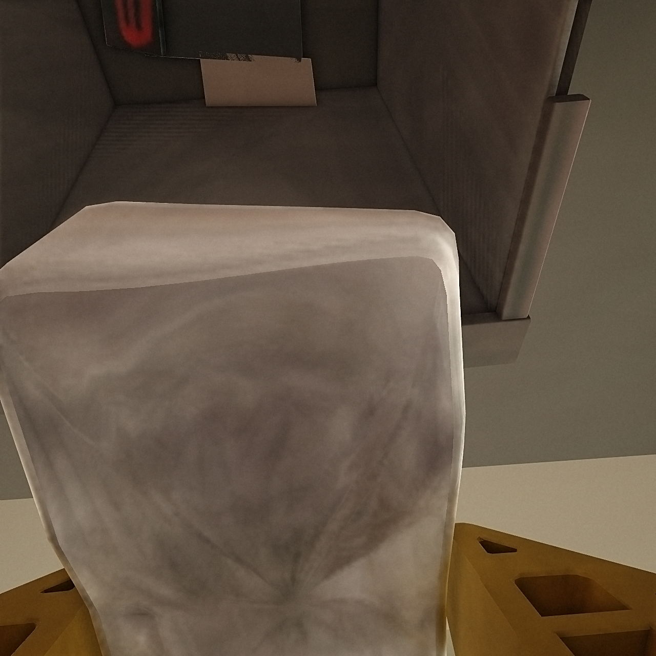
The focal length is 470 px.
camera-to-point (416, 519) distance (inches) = 3
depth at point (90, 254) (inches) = 2
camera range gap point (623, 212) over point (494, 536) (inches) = 38
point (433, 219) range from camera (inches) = 3
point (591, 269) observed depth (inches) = 46
